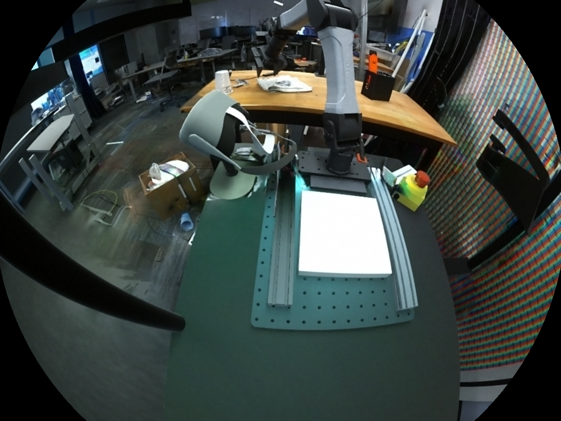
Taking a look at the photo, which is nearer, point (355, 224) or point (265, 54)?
point (355, 224)

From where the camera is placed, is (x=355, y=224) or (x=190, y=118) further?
(x=355, y=224)

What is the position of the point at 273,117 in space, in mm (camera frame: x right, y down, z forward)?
(-26, -357, 702)

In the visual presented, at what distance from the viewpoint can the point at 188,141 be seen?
330 millimetres

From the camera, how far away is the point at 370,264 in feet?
1.047

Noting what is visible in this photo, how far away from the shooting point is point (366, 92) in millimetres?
749

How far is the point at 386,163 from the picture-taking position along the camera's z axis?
548 millimetres

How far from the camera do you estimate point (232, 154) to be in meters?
0.545

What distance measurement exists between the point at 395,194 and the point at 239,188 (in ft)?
1.319

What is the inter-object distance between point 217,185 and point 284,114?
41.1 cm

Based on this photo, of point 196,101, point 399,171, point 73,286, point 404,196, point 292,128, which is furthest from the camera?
point 292,128

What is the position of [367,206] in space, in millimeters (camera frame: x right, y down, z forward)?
(190, -8, 400)

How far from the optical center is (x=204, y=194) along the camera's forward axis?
146.1cm

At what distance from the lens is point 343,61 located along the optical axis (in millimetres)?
303

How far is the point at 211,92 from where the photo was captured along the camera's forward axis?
0.350 metres

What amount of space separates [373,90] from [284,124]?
102.8 cm

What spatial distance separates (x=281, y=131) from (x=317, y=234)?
153.1cm
